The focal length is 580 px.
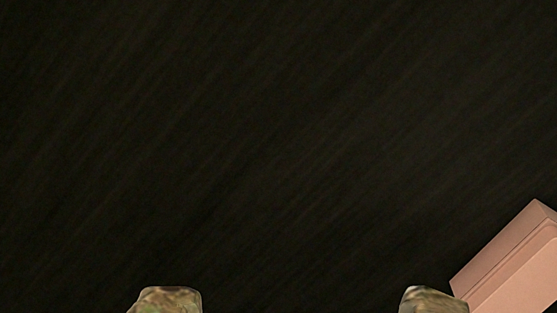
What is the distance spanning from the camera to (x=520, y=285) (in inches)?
6.42

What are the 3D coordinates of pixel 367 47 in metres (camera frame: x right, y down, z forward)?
(0.023, -0.028, 0.147)

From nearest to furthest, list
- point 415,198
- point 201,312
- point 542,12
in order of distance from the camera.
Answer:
point 201,312
point 542,12
point 415,198

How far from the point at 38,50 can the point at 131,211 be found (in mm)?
52

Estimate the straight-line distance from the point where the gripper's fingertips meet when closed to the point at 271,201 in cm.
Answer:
4.6

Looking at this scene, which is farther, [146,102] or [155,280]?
[155,280]

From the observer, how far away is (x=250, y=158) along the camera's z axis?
0.535ft

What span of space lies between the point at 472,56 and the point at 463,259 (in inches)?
2.58

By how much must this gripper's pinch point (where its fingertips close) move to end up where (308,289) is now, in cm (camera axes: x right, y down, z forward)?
(0.9, 1.3, 5.9)

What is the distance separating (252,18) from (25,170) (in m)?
0.079

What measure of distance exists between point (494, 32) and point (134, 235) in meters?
0.117

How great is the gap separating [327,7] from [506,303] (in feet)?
0.322

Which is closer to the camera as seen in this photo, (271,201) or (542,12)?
(542,12)

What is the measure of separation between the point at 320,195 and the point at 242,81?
41mm

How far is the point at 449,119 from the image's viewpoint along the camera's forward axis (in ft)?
0.514

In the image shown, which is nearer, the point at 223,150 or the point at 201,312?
the point at 201,312

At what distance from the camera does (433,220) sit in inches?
6.78

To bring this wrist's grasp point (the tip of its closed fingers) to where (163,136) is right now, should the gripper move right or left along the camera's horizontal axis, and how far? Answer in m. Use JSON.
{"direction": "left", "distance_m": 0.032}

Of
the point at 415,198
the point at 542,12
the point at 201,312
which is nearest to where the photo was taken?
the point at 201,312

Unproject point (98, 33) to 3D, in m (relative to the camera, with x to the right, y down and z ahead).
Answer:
(-0.046, -0.031, 0.147)

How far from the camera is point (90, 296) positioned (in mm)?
188

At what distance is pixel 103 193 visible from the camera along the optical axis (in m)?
0.169

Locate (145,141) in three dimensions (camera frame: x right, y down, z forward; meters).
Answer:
(-0.037, -0.004, 0.161)

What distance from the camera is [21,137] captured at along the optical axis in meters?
0.161

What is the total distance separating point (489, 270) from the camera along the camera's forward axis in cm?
16.9

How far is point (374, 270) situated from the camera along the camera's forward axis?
182 mm
